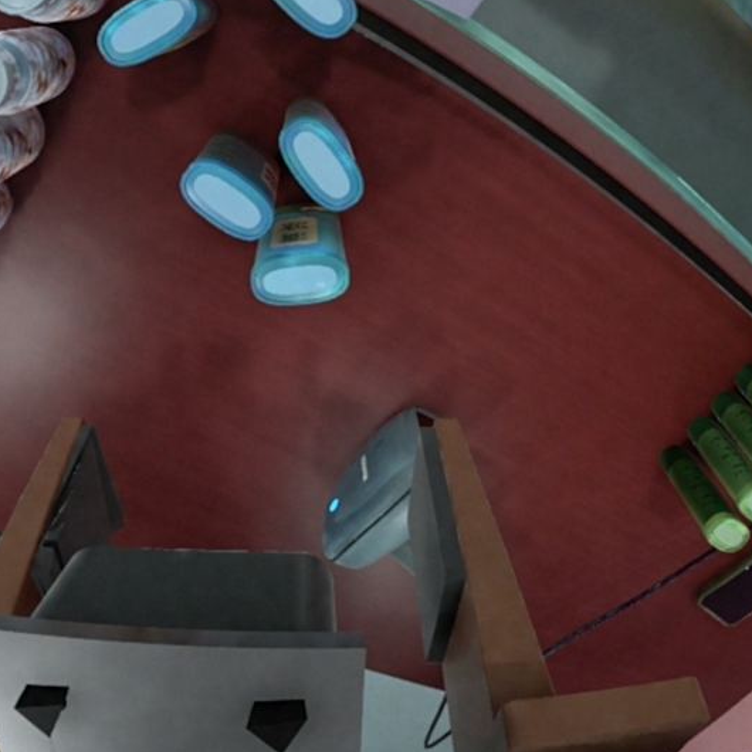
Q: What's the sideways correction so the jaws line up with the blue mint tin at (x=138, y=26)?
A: Approximately 5.3 cm to the left.
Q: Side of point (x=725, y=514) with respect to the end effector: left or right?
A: Hmm, right.
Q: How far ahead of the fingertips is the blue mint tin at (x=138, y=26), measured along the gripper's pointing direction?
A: Around 16.2 cm to go.
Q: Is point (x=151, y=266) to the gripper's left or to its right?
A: Left.
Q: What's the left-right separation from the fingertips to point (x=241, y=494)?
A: I'd say 3.4 cm to the left.
